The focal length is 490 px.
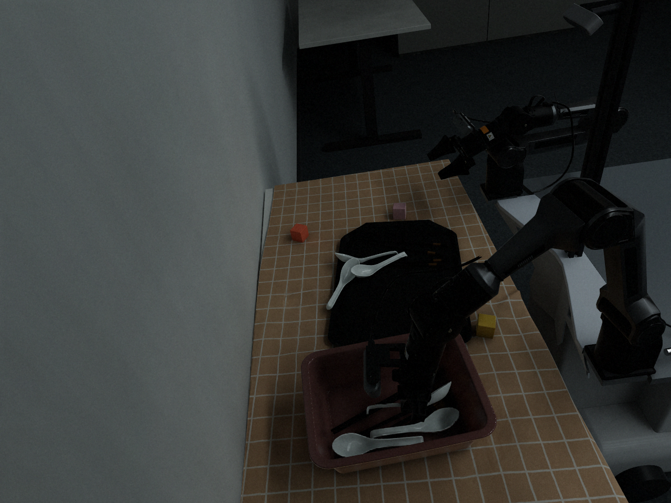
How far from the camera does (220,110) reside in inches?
43.77

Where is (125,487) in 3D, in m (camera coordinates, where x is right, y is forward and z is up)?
(-0.195, 0.456, -0.219)

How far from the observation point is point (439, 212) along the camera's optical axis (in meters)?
1.35

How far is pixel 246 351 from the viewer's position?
1.02 m

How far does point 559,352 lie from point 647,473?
437mm

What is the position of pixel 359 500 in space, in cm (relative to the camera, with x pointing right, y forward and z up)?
(3.8, 79.2, -40.1)

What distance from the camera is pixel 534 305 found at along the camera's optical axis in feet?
4.67

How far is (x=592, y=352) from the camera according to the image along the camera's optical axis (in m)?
0.93

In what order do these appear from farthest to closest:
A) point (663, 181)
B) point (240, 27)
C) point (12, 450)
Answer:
point (240, 27), point (663, 181), point (12, 450)

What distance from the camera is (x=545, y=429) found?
0.84m

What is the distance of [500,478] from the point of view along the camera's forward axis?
2.578 ft

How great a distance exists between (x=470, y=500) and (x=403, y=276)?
1.712 ft

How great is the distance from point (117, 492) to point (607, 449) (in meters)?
1.34

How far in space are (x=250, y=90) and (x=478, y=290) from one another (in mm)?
1203

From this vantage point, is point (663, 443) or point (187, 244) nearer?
point (187, 244)

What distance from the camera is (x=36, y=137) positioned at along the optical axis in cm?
40.0

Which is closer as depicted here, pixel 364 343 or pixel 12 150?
pixel 12 150

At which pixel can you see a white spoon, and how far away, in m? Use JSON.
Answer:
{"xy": [355, 448], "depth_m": 0.846}
